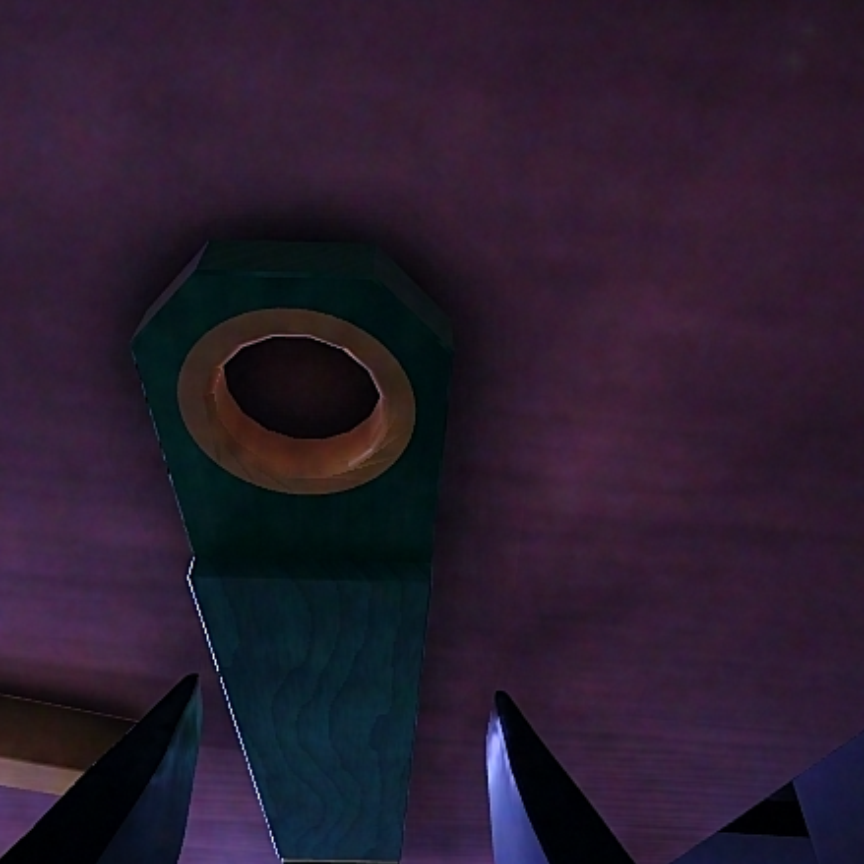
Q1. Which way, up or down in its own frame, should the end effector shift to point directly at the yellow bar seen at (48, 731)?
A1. down

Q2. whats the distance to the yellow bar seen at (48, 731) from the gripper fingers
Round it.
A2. approx. 6 centimeters

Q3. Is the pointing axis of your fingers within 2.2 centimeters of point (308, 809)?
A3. no

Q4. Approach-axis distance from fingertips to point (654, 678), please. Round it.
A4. approx. 1 centimeter

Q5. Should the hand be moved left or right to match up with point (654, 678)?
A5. right

